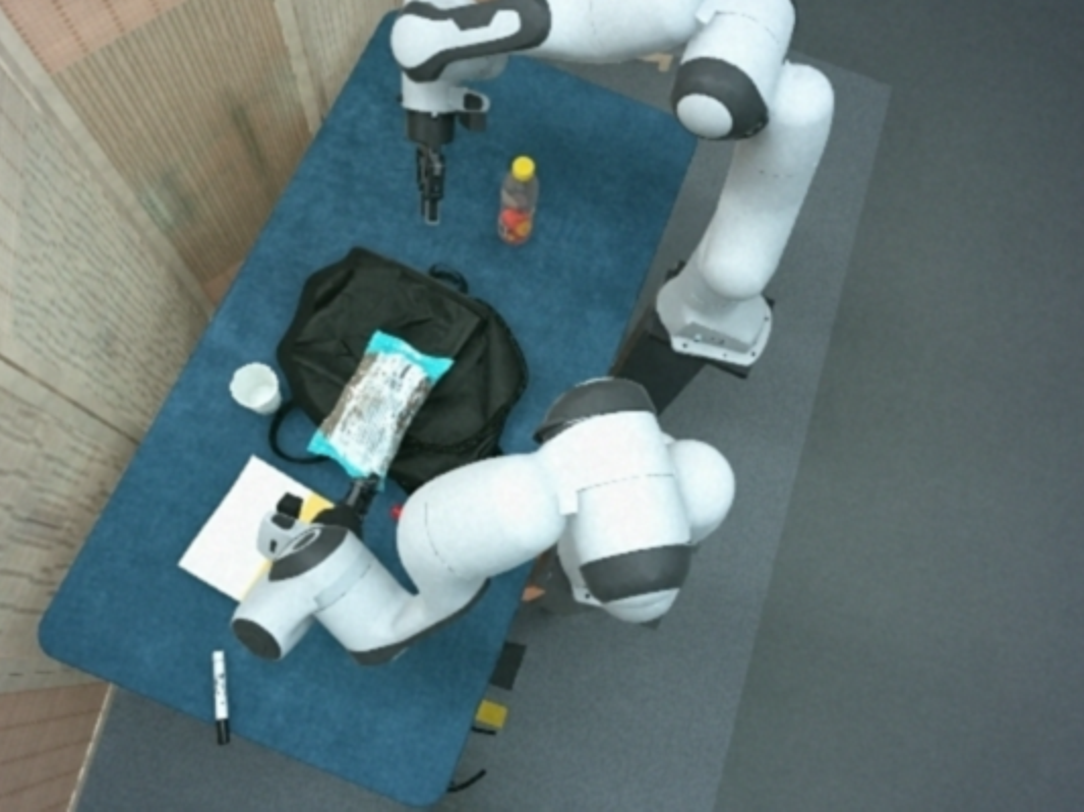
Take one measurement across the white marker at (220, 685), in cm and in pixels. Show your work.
Physical size ≈ 14.0 cm
Edges: (219, 651), (223, 744)
Size in pixels = √((223 - 219)² + (744 - 651)²) = 93 px
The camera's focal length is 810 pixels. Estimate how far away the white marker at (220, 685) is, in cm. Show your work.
Distance = focal length × physical size / size in pixels = 810 × 14.0 / 93 = 121.9 cm
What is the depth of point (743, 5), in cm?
90.9
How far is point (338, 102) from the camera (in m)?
1.615
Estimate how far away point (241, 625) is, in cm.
93.0
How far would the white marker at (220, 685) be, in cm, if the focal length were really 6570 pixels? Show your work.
Distance = focal length × physical size / size in pixels = 6570 × 14.0 / 93 = 989.0 cm
